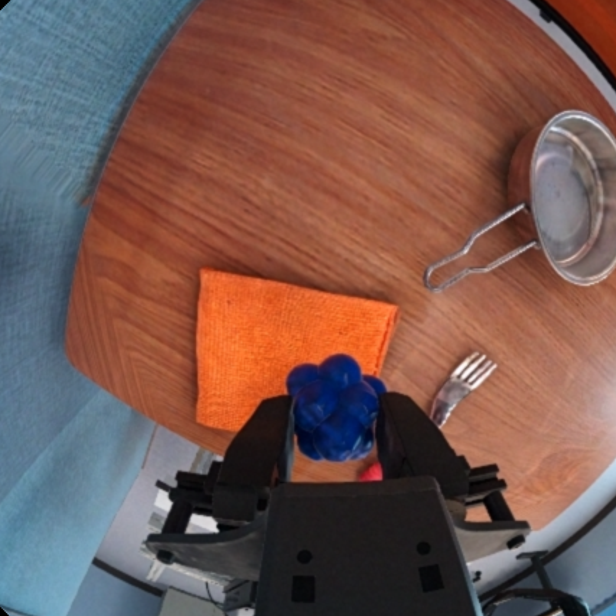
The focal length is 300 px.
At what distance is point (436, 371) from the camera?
173 mm

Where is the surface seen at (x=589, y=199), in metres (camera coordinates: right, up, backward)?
(0.185, 0.072, -0.127)

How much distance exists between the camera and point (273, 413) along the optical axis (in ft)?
0.326

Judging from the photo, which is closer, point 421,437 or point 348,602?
point 348,602

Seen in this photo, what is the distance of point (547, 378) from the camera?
17.4 centimetres

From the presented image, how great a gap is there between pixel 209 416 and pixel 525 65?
0.980ft

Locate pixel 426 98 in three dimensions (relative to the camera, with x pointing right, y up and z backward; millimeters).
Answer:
(61, 110, -122)

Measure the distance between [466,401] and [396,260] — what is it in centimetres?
11.4

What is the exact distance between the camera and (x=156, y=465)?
3.630 feet

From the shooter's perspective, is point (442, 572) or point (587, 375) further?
point (587, 375)

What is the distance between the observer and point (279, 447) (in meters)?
0.080

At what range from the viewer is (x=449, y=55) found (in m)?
0.111

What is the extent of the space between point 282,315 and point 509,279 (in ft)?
0.447

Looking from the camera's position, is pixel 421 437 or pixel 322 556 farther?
pixel 421 437

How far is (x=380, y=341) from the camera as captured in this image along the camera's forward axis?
0.526ft

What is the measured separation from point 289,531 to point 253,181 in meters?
0.146

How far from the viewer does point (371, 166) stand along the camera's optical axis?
137mm
